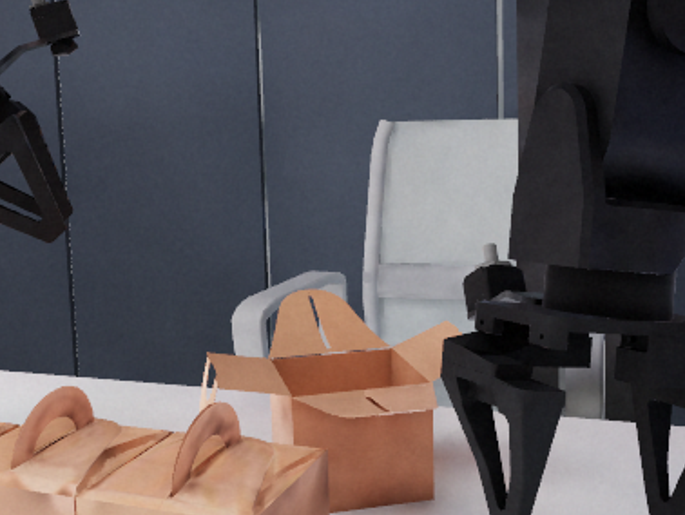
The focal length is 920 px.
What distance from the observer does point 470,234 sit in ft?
6.268

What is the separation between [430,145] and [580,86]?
1561 millimetres

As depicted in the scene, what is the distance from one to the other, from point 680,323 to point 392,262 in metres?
1.555

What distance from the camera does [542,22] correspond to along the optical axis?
0.977 m

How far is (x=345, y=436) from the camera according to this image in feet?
2.029

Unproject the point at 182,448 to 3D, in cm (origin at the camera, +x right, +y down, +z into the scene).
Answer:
(-7.9, 9.4, 46.1)

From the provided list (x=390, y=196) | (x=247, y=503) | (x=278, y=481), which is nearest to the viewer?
(x=247, y=503)

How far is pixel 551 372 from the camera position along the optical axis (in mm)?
1037

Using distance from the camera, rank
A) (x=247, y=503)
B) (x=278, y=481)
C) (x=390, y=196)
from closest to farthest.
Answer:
(x=247, y=503) → (x=278, y=481) → (x=390, y=196)

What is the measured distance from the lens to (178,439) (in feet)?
1.738

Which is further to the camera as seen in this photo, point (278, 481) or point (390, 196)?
point (390, 196)

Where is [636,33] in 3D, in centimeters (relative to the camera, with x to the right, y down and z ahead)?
(12.2, -9.3, 37.7)

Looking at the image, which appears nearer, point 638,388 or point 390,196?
point 638,388

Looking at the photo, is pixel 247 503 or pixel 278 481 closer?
pixel 247 503

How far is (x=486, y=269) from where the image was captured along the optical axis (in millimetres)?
491

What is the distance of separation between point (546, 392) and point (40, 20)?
40.5 centimetres

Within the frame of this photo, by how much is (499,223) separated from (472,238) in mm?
64

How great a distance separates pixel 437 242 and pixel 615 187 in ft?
5.029

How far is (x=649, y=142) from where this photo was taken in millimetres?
390

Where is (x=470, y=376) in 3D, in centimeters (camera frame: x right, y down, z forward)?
(5.5, 5.1, 39.9)

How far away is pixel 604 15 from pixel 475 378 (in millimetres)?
164

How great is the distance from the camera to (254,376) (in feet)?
2.095

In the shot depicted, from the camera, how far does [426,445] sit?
2.078 ft
